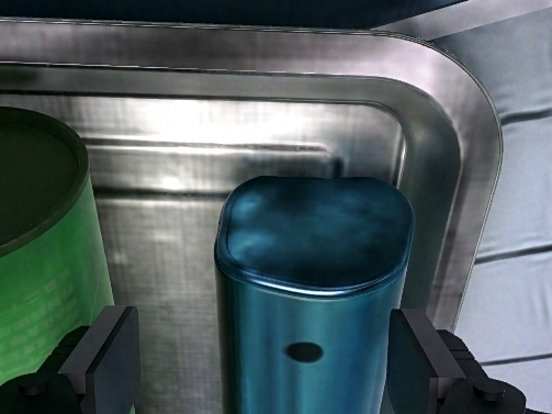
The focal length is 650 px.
1. Give the depth of the dark teal block located at (301, 323) relative to the camera. Answer in a sentence.
The depth is 6 inches.
2. What distance separates the spot at (400, 332) from the camera? Answer in a sentence.
I'd say 6 inches.
3. distance from camera to the spot at (460, 302)? Tell me briefly.
8 inches.
